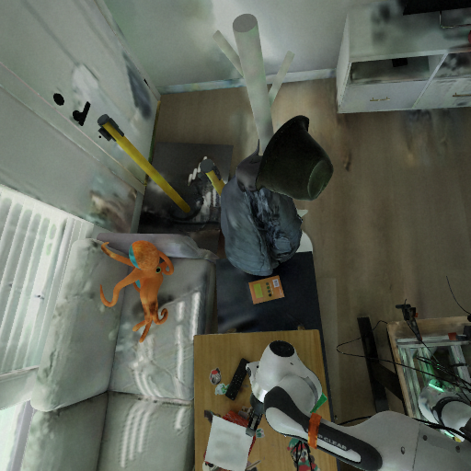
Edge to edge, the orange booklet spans 5 inches.
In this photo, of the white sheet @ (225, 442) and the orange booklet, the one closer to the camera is the white sheet.
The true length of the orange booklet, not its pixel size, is 7 inches.
